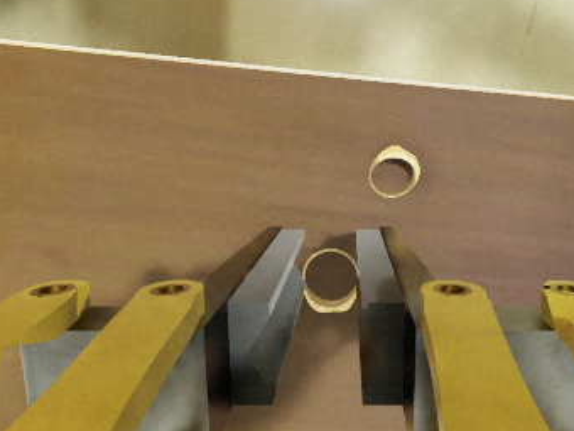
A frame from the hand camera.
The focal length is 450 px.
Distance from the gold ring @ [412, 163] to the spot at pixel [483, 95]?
3.9 cm.

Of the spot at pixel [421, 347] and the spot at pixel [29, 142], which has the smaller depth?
The spot at pixel [421, 347].

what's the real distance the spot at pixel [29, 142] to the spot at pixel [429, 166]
15.2 cm.

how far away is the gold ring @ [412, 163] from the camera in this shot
16.9 cm.

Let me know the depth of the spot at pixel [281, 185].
18.2 cm.

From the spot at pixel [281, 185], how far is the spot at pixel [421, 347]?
12.4 cm.

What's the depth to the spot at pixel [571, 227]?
18.5 cm.

